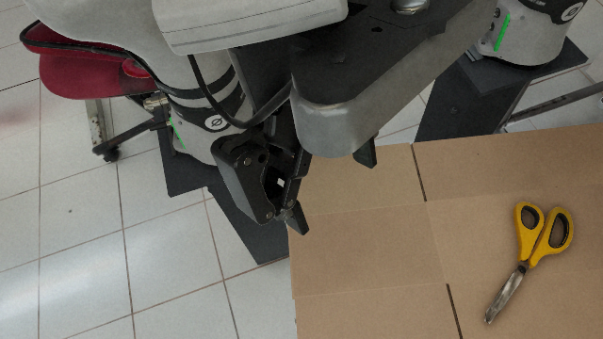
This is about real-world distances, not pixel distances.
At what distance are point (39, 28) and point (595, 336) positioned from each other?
4.550 feet

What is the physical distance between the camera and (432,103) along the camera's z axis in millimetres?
1016

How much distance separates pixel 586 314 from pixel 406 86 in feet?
1.803

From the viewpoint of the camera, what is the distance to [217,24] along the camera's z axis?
12.3cm

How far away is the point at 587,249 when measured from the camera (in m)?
0.556

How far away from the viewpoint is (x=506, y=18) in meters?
0.668

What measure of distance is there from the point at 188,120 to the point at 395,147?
34.3 cm

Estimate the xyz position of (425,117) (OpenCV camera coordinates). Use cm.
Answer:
(35.1, -14.8, 108.5)

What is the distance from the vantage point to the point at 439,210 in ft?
1.967

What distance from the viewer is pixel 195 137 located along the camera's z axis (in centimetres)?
61.1

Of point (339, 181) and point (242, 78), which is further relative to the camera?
point (339, 181)

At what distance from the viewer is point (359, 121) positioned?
13.7cm

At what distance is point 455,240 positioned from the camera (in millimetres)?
575

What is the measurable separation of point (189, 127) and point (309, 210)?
0.753 feet

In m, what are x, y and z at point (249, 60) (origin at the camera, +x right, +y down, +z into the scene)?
(-0.027, -0.055, 0.195)

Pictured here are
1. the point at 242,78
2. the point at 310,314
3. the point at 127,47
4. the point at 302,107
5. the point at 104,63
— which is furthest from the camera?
the point at 104,63

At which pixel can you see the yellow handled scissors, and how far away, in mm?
(524,247), 550 mm

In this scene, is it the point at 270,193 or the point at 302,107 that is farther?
the point at 270,193
